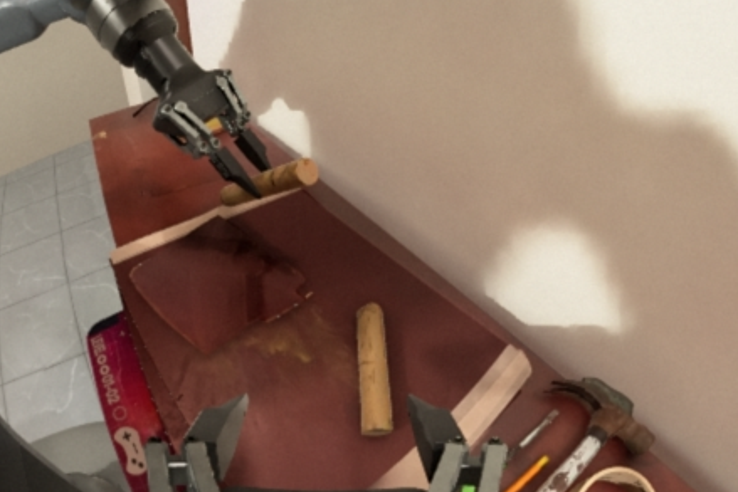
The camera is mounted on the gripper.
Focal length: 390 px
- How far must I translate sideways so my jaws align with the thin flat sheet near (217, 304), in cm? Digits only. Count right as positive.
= -10.8
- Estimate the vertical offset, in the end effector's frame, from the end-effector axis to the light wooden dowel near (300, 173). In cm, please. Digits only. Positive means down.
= -12.9
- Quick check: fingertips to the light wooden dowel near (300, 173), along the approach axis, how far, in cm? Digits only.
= 12.4
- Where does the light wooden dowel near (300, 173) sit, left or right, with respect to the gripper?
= left
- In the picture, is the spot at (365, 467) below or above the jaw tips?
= below
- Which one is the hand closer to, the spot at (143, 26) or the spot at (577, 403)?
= spot at (577, 403)
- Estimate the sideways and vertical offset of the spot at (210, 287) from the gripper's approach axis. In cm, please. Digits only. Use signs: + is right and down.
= -12.0, -2.1
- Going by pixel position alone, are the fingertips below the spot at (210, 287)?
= yes
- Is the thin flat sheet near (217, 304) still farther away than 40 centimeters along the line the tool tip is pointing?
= no
